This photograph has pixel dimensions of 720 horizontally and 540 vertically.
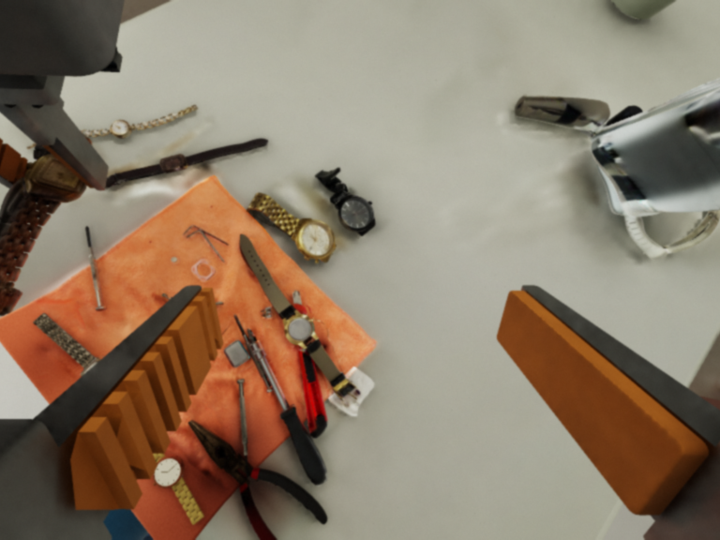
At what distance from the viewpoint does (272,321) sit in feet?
1.076

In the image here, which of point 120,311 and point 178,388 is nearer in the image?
point 178,388

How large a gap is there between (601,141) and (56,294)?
689 mm

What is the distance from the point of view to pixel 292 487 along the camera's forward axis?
28.5 cm

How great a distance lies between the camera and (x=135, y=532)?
17.52 inches

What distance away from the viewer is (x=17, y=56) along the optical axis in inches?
2.86

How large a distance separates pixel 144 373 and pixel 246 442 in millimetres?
302

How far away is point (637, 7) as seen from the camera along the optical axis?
593 millimetres

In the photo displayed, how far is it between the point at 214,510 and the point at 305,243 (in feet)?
0.921

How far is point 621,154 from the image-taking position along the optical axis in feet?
1.353

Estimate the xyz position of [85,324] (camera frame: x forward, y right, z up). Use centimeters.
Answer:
(28.3, -28.9, -5.7)

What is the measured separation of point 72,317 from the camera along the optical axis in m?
0.282

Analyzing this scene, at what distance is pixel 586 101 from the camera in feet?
1.550

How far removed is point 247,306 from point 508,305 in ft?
0.996

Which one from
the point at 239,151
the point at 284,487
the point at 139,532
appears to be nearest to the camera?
the point at 284,487

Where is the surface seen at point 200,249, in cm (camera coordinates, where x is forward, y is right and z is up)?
(32.8, -19.0, 2.3)
